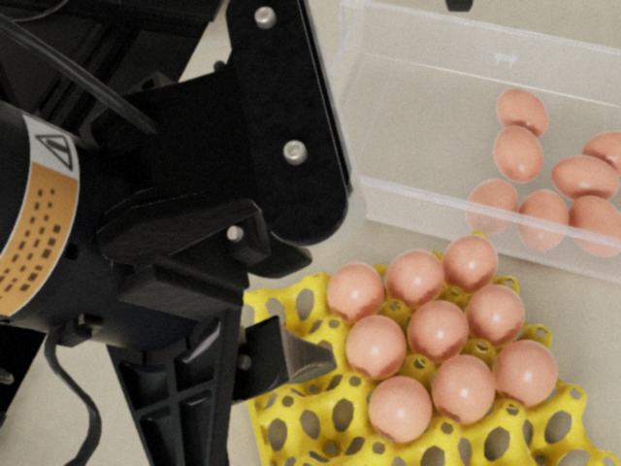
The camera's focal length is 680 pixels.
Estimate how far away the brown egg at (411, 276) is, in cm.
50.1
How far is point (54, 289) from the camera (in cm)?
17.6
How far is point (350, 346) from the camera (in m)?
0.48
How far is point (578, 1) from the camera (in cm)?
83.5
